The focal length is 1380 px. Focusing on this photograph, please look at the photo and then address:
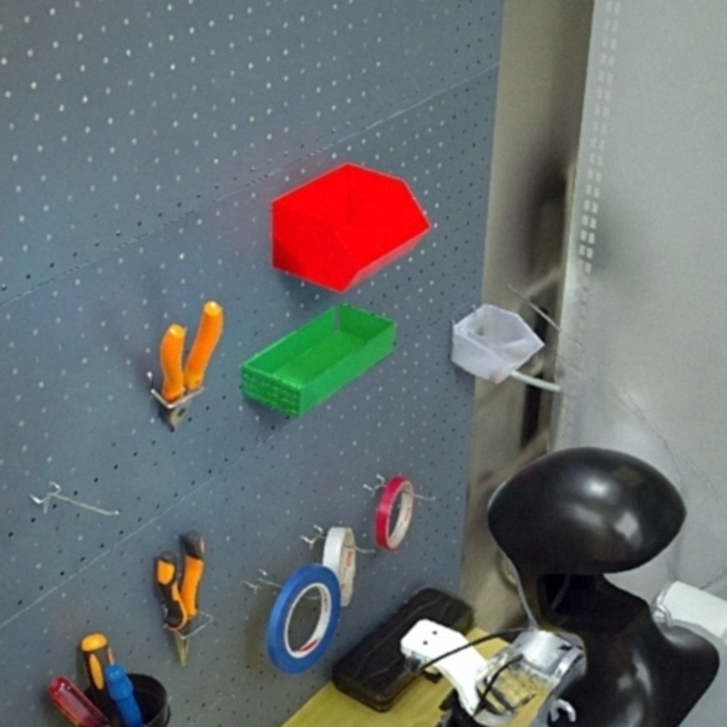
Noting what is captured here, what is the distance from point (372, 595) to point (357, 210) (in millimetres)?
580

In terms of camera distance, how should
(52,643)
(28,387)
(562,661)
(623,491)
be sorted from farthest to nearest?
(562,661) → (52,643) → (28,387) → (623,491)

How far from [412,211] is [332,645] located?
2.039 ft

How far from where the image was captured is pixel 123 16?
1.082m

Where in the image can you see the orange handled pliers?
(201, 354)

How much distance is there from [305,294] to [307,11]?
0.295 metres

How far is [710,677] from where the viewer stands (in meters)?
1.062

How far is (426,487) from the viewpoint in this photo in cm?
180.7

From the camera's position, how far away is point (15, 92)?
1.017m

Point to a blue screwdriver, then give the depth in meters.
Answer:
(120, 684), 1.255 meters

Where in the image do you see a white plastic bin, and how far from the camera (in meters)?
(496, 329), 1.776 meters

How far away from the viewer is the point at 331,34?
4.312ft

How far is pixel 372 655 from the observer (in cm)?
175.7

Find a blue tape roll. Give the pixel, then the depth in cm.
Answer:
(313, 575), 148.4 cm

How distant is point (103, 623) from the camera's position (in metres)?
1.320

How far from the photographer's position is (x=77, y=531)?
124.2cm

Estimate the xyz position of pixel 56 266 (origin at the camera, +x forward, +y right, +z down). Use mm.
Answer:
(1111, -247, -78)

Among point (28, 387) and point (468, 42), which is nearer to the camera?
point (28, 387)

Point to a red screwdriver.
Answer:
(89, 721)

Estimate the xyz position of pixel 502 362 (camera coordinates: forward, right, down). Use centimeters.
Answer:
(169.5, 17.0, -0.2)

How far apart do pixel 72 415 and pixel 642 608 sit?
50.1cm

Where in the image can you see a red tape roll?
[381, 522]

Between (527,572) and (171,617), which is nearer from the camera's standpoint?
(527,572)
